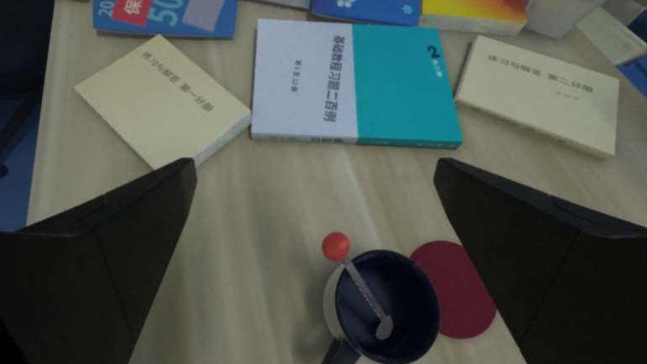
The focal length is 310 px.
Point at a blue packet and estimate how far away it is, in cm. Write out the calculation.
Location: (178, 11)
Opposite edges: (93, 0), (238, 0)
Span in the image = 238 - 93 = 145 px
Actual span: about 22.0 cm
Depth = focal length * actual span / span in the image = 310 * 22.0 / 145 = 47.0 cm
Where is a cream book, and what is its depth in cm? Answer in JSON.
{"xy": [571, 96], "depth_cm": 40.7}
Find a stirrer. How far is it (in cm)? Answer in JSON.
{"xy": [336, 241], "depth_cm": 23.4}
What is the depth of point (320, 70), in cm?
42.3
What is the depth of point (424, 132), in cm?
37.8
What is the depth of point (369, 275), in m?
0.317
